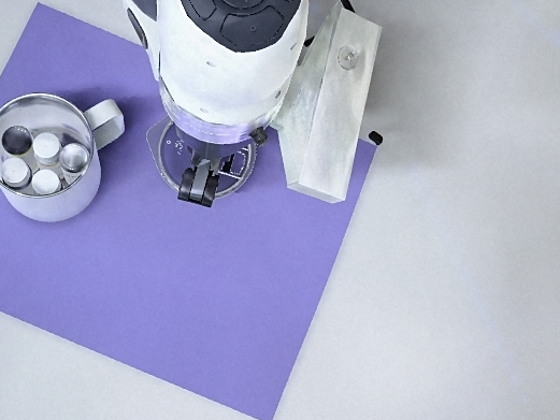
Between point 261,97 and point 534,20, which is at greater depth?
point 534,20
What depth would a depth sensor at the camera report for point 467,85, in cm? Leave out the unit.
102.9
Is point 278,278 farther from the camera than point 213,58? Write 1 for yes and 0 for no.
1
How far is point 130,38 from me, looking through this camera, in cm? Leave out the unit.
100.7
